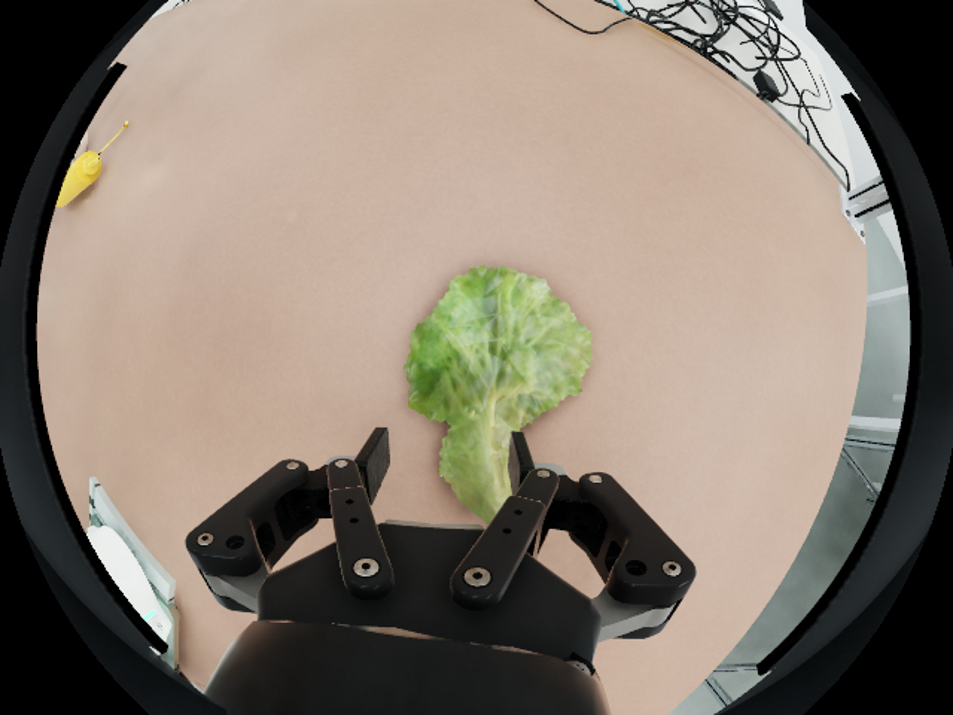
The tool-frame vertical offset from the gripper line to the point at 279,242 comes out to 12.2 cm up.
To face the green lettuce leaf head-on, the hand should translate 2.5 cm right and 1.9 cm up.
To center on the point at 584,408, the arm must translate right.
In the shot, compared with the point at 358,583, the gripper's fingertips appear higher.
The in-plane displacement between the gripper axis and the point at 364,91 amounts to 9.5 cm left and 28.2 cm up.
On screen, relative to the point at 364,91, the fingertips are lower.
